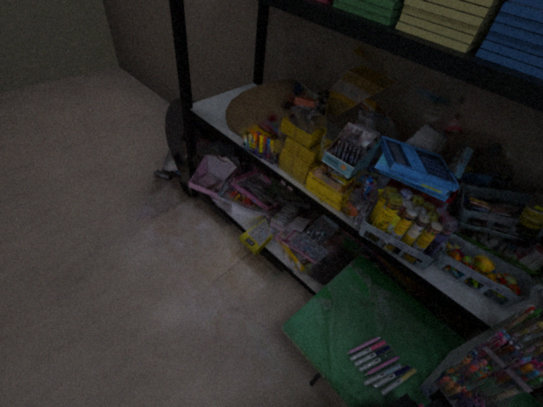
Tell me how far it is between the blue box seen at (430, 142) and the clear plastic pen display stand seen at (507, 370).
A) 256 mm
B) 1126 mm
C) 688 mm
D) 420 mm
C) 688 mm
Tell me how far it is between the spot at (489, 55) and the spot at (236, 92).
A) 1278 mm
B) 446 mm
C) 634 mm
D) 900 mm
A) 1278 mm
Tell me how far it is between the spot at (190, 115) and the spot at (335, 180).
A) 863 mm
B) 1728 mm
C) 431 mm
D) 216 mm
A) 863 mm
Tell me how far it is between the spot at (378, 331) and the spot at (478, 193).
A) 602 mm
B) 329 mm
A) 602 mm
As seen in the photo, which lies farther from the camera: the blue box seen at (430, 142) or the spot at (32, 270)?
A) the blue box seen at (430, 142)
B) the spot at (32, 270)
B) the spot at (32, 270)
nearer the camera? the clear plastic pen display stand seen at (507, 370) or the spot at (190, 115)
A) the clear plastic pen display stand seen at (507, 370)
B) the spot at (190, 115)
A) the clear plastic pen display stand seen at (507, 370)
